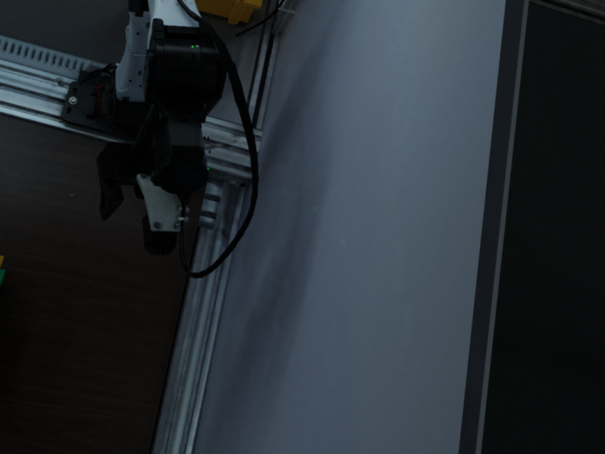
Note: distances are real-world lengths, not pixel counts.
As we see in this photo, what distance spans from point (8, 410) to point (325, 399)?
0.70m

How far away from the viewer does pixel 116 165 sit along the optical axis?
1186 mm

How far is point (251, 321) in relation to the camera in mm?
1374

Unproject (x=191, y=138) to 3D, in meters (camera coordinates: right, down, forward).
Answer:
(-0.120, -0.096, 1.084)

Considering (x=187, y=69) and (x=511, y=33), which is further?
(x=187, y=69)

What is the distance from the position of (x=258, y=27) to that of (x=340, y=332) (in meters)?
0.94

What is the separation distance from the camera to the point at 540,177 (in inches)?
72.01

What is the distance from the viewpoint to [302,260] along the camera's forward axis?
1.16m

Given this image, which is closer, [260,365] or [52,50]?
[260,365]

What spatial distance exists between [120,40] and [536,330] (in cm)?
86.4

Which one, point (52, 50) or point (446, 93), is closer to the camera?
point (446, 93)

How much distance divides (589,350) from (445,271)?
44.42 inches

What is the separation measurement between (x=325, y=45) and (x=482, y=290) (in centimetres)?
66.7

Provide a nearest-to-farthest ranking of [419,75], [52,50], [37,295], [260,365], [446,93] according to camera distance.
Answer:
[446,93] < [419,75] < [260,365] < [37,295] < [52,50]

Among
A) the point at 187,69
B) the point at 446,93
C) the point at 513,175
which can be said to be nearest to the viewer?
the point at 446,93

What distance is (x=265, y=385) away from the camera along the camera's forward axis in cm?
119.4

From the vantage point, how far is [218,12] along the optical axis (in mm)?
1731

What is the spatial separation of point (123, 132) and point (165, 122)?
0.49 metres

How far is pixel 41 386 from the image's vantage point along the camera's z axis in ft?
4.88

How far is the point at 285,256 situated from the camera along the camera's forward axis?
1262 mm

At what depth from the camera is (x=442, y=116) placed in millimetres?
802

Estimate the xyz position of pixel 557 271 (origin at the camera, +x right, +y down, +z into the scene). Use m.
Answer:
(0.453, 0.078, 1.783)

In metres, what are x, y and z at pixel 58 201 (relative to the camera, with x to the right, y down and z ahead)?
(-0.382, -0.040, 1.573)
